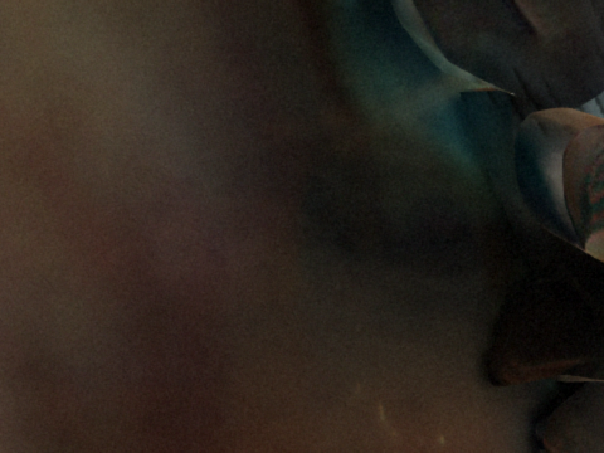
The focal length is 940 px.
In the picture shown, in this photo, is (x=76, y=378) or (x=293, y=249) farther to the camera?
(x=293, y=249)

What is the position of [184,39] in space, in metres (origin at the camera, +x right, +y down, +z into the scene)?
(-0.029, -0.046, 0.231)

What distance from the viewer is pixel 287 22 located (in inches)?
10.14

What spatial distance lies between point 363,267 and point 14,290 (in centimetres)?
10.6

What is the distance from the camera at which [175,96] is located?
227 mm

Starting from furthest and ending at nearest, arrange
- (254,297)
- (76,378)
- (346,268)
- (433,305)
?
1. (433,305)
2. (346,268)
3. (254,297)
4. (76,378)

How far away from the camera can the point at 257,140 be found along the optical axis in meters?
0.244

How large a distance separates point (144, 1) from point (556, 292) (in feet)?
0.547

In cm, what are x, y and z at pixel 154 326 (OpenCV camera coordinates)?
(-3.3, 2.3, 21.3)

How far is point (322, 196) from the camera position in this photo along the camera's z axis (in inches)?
10.16

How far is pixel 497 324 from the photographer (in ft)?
1.011

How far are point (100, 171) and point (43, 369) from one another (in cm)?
4.5

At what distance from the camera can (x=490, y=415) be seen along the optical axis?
0.298m

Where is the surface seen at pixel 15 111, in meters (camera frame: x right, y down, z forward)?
(-0.059, -0.024, 0.197)

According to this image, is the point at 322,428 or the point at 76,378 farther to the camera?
the point at 322,428

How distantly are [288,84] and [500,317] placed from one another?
11.1 centimetres

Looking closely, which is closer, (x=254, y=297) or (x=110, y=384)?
(x=110, y=384)

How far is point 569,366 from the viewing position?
312 mm

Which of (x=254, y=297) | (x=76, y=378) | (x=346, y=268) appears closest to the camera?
(x=76, y=378)

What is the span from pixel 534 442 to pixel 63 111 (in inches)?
7.67

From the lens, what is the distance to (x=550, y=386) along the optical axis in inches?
12.82

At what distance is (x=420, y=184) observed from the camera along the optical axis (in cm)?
29.0

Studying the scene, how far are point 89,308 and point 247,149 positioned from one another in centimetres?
6.2
